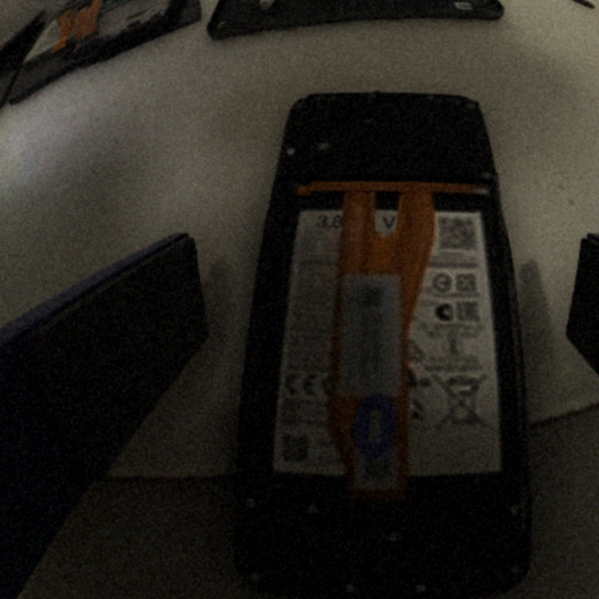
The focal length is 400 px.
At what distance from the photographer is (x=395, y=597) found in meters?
0.073

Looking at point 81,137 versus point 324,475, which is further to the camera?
point 81,137

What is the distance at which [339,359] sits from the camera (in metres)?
0.098

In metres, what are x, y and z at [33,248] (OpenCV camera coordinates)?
(-0.117, -0.019, 0.148)

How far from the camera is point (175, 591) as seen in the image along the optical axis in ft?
0.333

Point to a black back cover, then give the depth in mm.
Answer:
(296,4), 186 mm

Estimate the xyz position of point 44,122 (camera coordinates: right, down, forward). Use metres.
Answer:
(-0.156, -0.097, 0.188)

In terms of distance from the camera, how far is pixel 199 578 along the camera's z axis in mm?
102

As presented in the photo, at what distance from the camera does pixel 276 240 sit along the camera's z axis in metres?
0.117

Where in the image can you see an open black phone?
(343, 418)

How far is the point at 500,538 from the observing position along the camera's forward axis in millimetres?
73

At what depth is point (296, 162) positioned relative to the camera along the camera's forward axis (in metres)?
0.125

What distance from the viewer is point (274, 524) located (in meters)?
0.085

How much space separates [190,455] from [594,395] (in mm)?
114

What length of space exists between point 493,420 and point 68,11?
0.382 meters

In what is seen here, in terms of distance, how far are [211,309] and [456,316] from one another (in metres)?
0.071

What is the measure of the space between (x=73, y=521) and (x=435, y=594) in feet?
0.399

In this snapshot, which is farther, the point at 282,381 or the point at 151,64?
the point at 151,64

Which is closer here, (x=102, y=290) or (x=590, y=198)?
(x=102, y=290)
